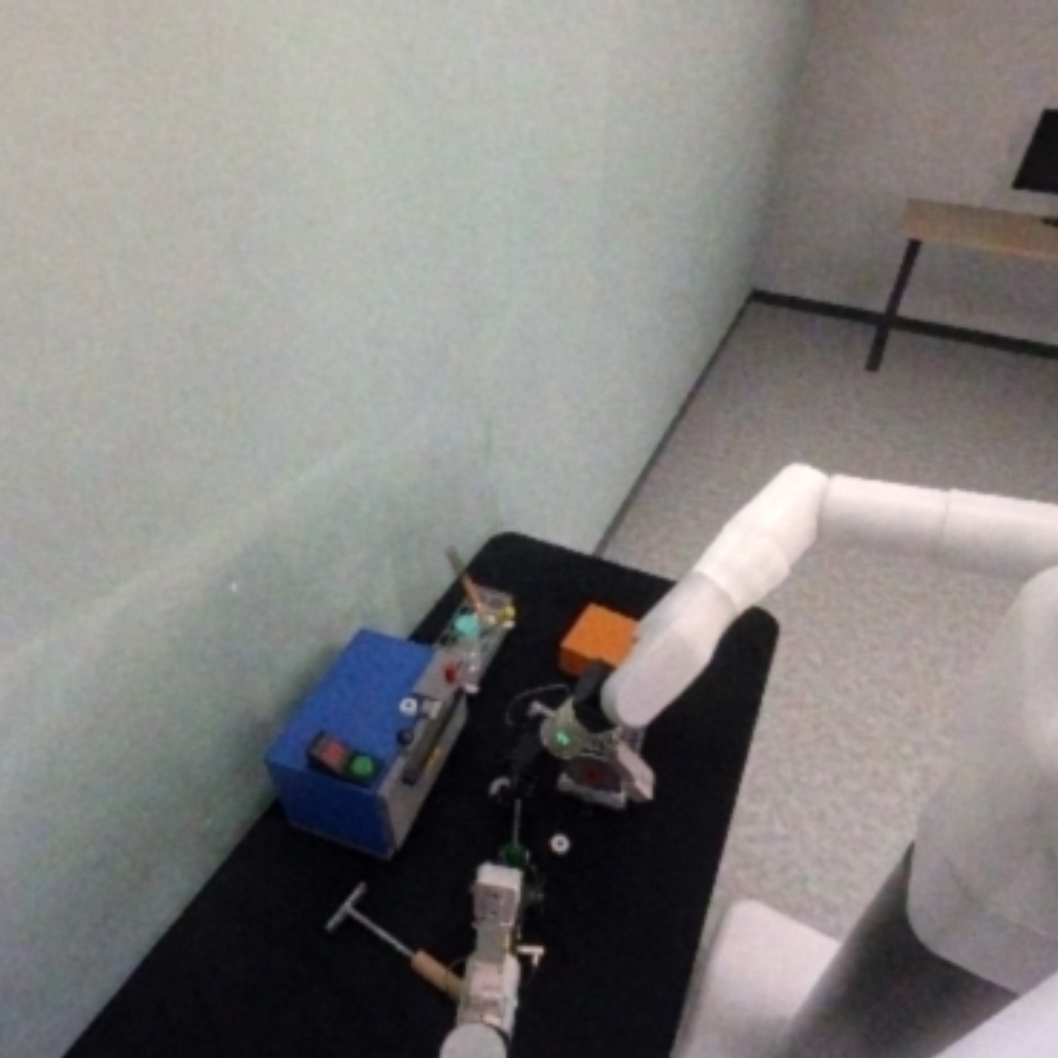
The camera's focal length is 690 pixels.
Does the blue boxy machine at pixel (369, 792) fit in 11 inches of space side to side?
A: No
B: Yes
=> B
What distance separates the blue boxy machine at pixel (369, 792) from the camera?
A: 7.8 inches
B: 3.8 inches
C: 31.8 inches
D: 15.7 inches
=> C
